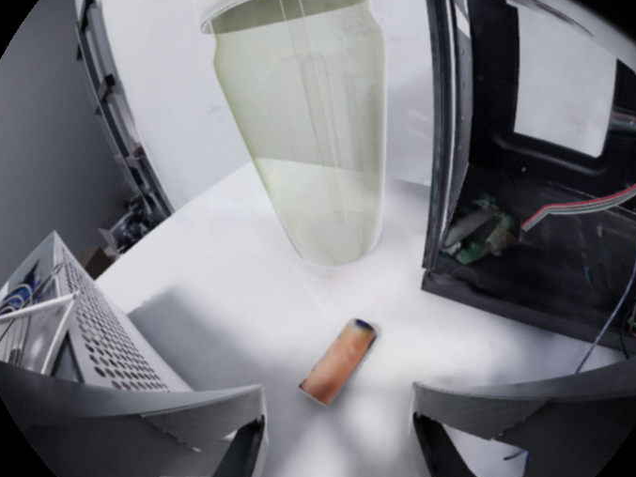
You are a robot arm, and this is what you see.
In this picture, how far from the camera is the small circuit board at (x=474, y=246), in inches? 5.6
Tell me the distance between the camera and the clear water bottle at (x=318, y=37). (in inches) 2.7
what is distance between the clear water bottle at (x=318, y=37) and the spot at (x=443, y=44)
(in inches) 1.7
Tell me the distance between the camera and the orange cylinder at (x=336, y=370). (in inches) 4.0
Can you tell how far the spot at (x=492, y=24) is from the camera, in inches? 4.7
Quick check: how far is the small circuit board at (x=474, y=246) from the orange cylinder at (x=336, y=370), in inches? 4.5
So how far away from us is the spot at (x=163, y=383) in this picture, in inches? 3.3
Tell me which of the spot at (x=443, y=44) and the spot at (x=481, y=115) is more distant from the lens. spot at (x=481, y=115)
